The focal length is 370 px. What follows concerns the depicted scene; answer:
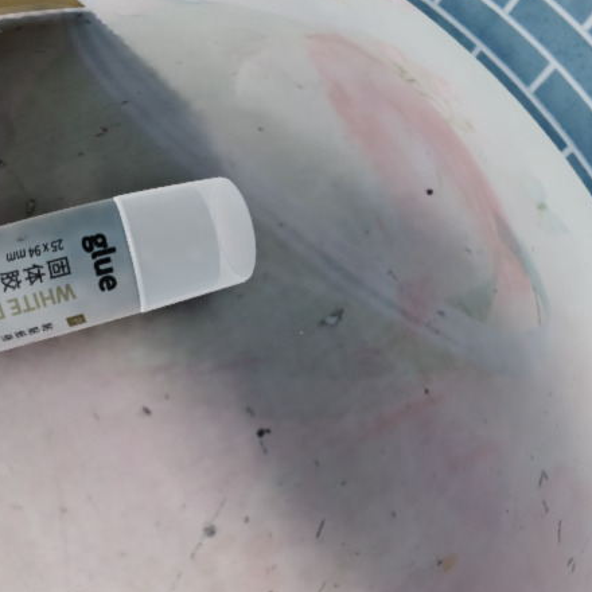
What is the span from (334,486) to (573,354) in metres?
0.136

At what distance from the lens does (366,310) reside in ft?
0.350

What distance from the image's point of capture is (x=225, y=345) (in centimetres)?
8.8

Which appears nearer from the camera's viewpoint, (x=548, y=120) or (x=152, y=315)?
(x=152, y=315)

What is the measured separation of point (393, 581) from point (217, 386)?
74 millimetres

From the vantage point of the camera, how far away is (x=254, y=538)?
0.073 metres

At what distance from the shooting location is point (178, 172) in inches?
3.96

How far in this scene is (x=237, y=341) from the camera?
0.090 meters

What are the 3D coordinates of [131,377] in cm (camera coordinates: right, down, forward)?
(-3.6, 1.9, 7.7)

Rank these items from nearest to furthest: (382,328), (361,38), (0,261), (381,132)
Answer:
(0,261) → (382,328) → (381,132) → (361,38)

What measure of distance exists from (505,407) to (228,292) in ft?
0.336

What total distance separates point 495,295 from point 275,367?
95 mm

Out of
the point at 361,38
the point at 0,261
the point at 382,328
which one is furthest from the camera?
the point at 361,38

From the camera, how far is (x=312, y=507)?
8.1cm

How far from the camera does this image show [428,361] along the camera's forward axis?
109 millimetres

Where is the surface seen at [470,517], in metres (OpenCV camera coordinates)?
(0.056, 0.069, 0.095)

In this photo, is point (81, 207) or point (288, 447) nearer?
point (81, 207)

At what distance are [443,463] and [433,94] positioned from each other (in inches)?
7.22

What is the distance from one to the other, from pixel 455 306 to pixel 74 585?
0.443ft

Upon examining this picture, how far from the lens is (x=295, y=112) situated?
0.129 m

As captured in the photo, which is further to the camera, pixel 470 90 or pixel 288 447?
pixel 470 90

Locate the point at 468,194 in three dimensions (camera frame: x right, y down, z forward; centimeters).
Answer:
(7.8, -4.3, 15.1)

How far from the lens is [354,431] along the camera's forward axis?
0.302 feet
